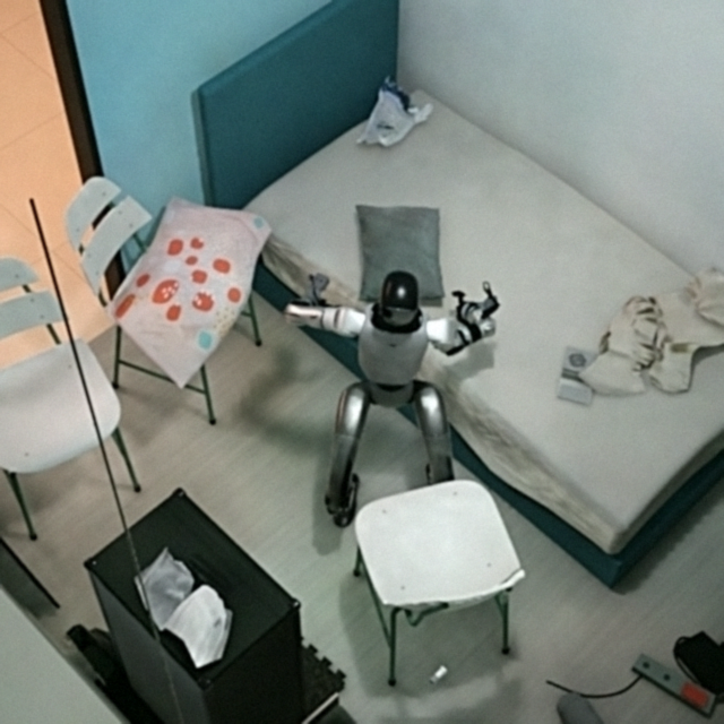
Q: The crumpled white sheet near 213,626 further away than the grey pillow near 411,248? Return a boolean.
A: False
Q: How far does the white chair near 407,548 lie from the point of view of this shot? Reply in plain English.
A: The white chair near 407,548 sits about 3.94 m away.
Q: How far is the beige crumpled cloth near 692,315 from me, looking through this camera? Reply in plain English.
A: About 4.46 m from the camera.
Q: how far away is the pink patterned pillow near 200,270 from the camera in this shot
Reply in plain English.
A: It's roughly 4.39 m from the lens.
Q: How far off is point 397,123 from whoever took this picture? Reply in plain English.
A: Close to 4.91 m.
